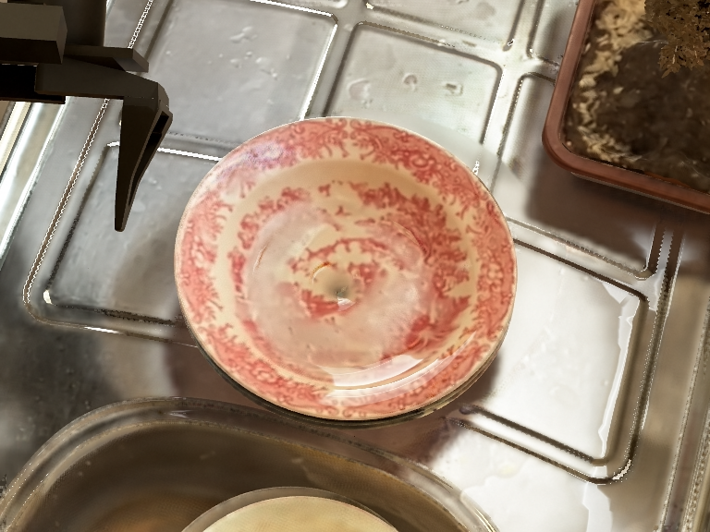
Tell me how far into the scene the spot at pixel [446, 310] sits, measured from the camera. Use metres.
1.67m.
depth of the red patterned dish at [397, 193]
Use metres.
1.72m.
Depth reading at the spot at pixel [163, 503] (metres)?
1.73m.
Depth to the spot at pixel [633, 413], please. Use metres.
1.70m.
How far back from the lens is the spot at pixel [348, 56] (metres)?
1.81m.
What depth would a depth sensor at the camera report for the spot at pixel [424, 182] (metres)?
1.71m.
How far is the spot at pixel [688, 486] from where the picture was taken (metres)?
1.66m.
How much is the distance from the red patterned dish at [397, 193] to the spot at pixel [55, 294] (metres)?
0.24m.
